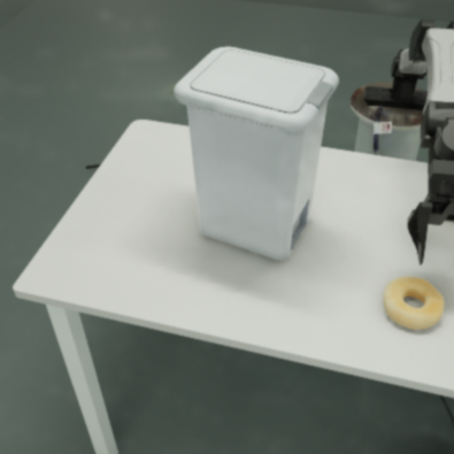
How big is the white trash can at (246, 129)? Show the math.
Real span: about 37.0 cm
Edges: (223, 241), (263, 54)
Span in pixels = sqrt((263 - 223)^2 + (241 - 54)^2) = 191 px
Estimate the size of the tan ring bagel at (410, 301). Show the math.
Real span: about 10.5 cm
Edges: (382, 295), (443, 310)
Span in pixels = sqrt((443 - 382)^2 + (310 - 295)^2) = 63 px
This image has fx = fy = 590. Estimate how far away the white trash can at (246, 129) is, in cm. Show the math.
Distance from the camera = focal length * real span / span in pixels = 590 * 37.0 / 191 = 114.3 cm
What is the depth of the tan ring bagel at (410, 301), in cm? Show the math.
Distance from the camera = focal length * real span / span in pixels = 590 * 10.5 / 63 = 98.3 cm
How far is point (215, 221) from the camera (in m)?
1.160
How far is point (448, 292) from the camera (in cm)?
108.9
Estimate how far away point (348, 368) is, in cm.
97.6
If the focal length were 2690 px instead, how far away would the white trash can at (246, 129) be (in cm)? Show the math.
Distance from the camera = focal length * real span / span in pixels = 2690 * 37.0 / 191 = 521.1 cm
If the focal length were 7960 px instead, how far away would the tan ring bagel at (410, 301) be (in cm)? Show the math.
Distance from the camera = focal length * real span / span in pixels = 7960 * 10.5 / 63 = 1326.7 cm
